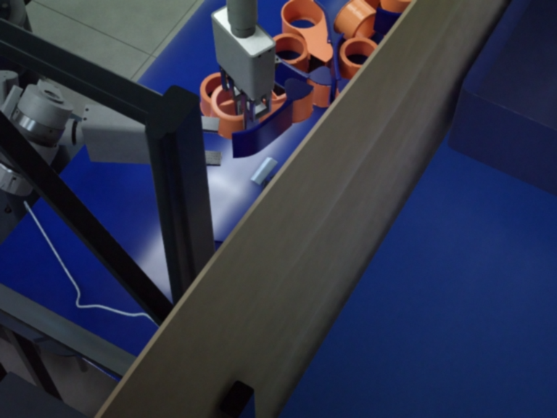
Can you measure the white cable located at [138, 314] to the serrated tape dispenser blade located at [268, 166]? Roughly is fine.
0.4 meters

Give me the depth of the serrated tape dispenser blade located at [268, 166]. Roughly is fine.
1.7 meters

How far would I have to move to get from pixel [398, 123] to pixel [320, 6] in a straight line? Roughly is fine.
0.6 meters

